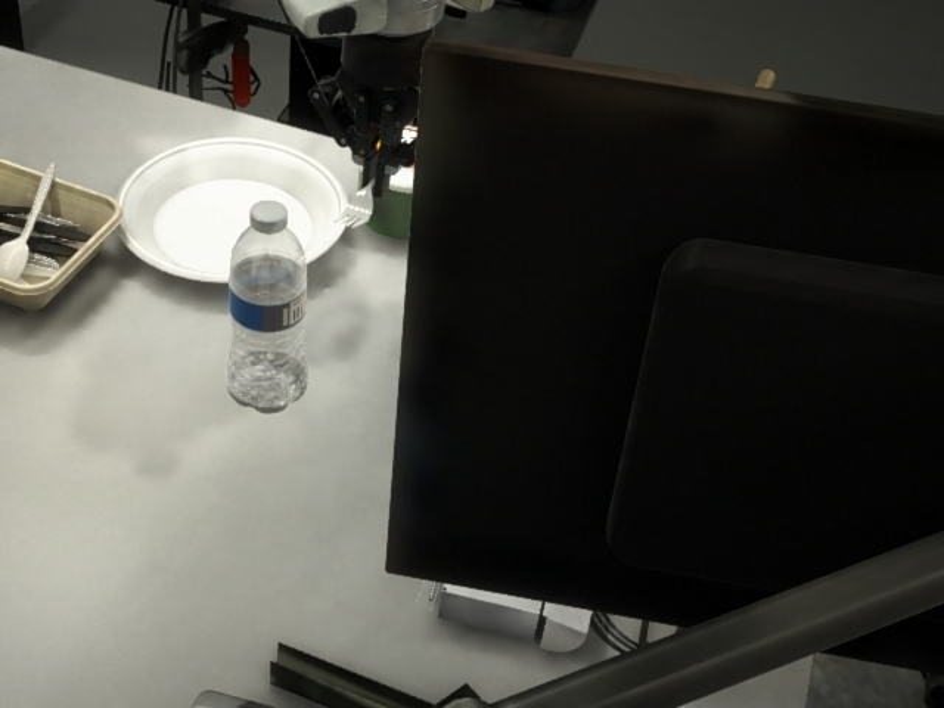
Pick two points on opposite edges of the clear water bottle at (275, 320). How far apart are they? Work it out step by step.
True size ≈ 5.9 cm
Edges: (230, 319), (303, 321)
Apparent size = sqrt((303 - 230)^2 + (321 - 319)^2) = 73 px
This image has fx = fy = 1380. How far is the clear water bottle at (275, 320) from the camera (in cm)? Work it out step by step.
Depth = focal length * true size / apparent size = 1380 * 5.9 / 73 = 111.5 cm
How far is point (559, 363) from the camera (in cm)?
75.1
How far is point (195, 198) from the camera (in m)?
1.391
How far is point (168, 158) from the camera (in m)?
1.395
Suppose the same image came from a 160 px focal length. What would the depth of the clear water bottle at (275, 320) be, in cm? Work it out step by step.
Depth = focal length * true size / apparent size = 160 * 5.9 / 73 = 12.9 cm
